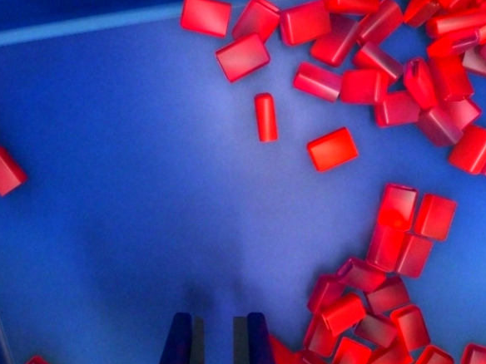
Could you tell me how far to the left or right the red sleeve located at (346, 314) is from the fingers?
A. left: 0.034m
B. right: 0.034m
B
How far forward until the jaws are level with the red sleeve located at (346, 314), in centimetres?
1.9cm
